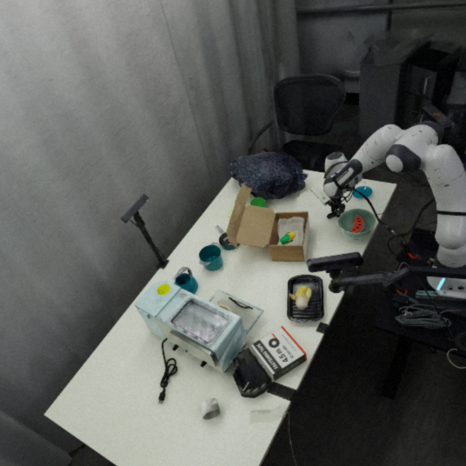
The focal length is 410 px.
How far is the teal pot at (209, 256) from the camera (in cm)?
208.0
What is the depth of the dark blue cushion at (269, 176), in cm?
228.2
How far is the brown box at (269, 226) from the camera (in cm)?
197.8
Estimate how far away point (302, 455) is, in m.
2.14
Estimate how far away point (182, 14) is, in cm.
212.3
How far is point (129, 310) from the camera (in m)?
2.02
